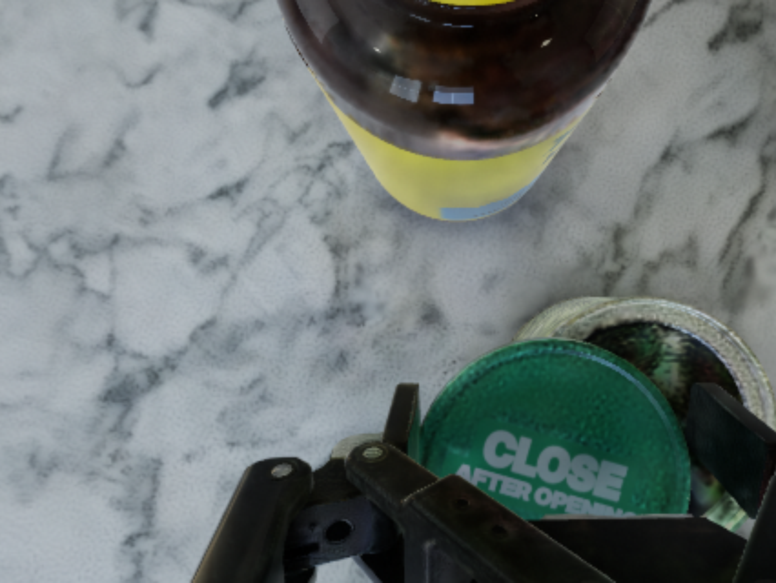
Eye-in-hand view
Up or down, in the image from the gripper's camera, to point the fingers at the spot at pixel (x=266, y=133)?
up
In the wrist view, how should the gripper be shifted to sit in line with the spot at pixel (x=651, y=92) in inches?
right 2.3, then up 4.2
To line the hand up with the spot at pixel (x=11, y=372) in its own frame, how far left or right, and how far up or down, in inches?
left 8.8, then down 0.5
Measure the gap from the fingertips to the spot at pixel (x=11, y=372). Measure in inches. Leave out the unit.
9.0
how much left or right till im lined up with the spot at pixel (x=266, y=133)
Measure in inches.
left 4.5
